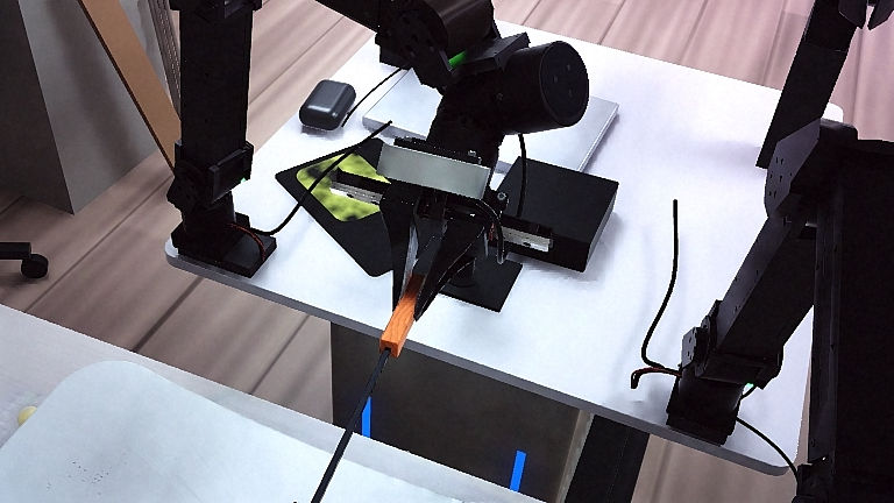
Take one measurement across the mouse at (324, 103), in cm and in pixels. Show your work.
True size ≈ 6.0 cm
Edge pixels: (311, 94), (344, 116)
Apparent size = √((344 − 311)² + (116 − 94)²) = 40 px
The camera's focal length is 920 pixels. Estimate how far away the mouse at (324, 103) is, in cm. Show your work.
Distance from the camera = focal length × true size / apparent size = 920 × 6.0 / 40 = 138.0 cm
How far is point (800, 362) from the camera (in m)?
1.036
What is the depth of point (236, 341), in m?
2.009
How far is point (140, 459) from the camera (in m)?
0.820
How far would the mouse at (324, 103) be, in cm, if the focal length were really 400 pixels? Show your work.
Distance from the camera = focal length × true size / apparent size = 400 × 6.0 / 40 = 60.0 cm
